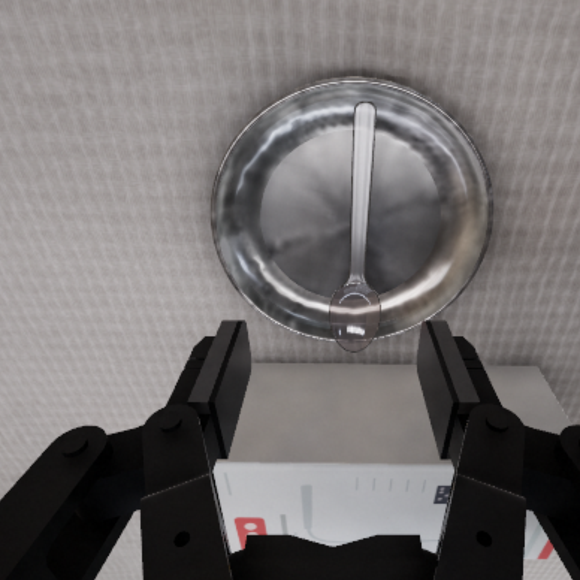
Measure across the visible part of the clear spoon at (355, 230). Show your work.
Physical size: about 13.2 cm
Edge pixels: (355, 106), (355, 352)
Size in the image = 352 - 106 = 246 px
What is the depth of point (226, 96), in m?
0.185
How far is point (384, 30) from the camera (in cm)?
17.1
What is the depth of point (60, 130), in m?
0.194
